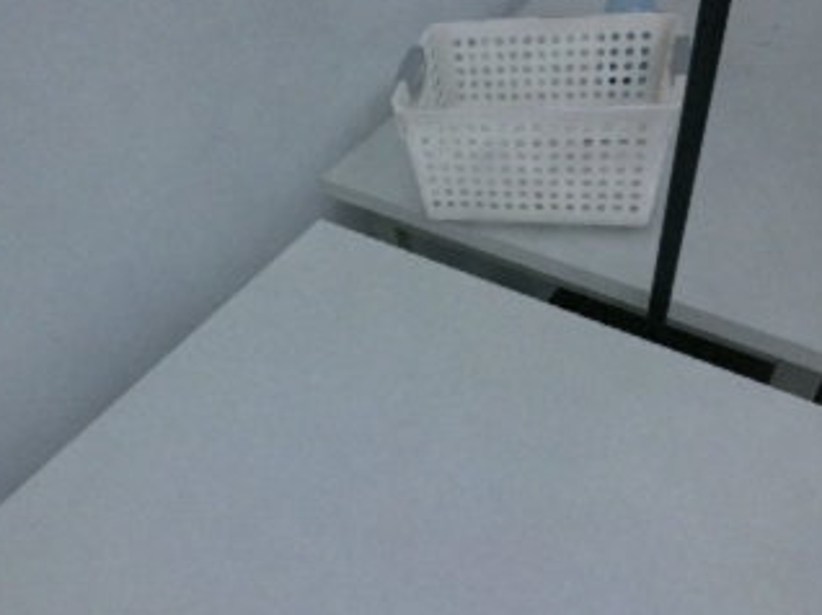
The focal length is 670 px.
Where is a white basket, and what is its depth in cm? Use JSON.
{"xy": [544, 177], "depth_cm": 64.3}
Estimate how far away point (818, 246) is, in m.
0.618
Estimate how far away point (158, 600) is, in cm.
48.4
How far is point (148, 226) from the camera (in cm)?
64.7
